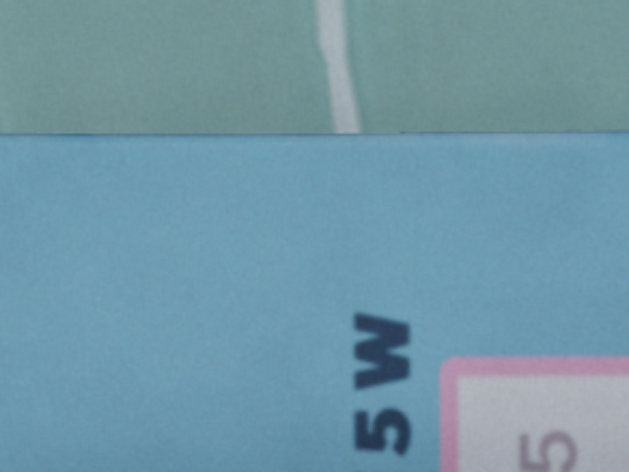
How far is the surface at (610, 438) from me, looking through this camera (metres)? about 0.157 metres
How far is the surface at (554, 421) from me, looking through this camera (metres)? about 0.158 metres
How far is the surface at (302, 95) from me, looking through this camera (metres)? about 0.246 metres
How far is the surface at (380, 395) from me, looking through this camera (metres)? about 0.158 metres
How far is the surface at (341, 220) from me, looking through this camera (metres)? about 0.159 metres
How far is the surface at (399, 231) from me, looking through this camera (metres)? about 0.159 metres
